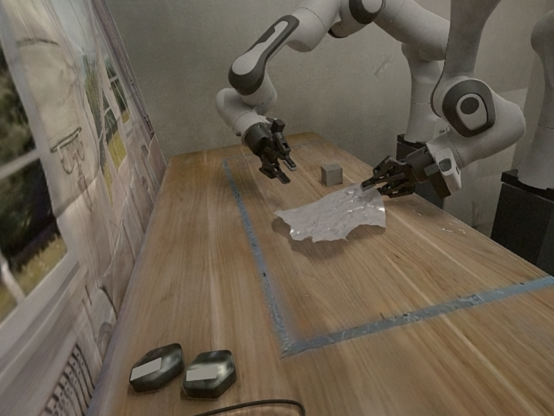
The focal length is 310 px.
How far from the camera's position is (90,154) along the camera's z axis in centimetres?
47.4

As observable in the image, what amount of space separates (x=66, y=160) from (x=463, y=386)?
0.563 metres

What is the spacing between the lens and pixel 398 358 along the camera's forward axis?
420 mm

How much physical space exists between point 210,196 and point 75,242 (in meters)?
0.605

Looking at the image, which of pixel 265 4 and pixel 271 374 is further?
pixel 265 4

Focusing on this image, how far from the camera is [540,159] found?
0.741 m

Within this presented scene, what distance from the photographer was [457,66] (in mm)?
694

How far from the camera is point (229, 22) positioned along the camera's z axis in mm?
1354

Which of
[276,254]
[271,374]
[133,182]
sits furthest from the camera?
[133,182]

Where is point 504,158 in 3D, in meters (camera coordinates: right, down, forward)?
(1.440, -0.315, 1.968)

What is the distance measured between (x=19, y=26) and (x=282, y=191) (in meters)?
0.726

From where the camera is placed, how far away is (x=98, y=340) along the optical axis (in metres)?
0.479

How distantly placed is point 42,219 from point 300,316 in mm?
377

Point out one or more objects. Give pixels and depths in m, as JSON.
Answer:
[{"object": "aluminum foil", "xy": [321, 221], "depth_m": 0.750}, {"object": "grey block", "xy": [328, 178], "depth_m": 0.949}]

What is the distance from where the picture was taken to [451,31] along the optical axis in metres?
0.665

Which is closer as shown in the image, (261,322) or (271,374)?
(271,374)

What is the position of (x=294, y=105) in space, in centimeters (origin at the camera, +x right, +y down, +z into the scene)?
(8.9, -51.3, 155.5)

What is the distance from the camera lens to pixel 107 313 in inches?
20.77
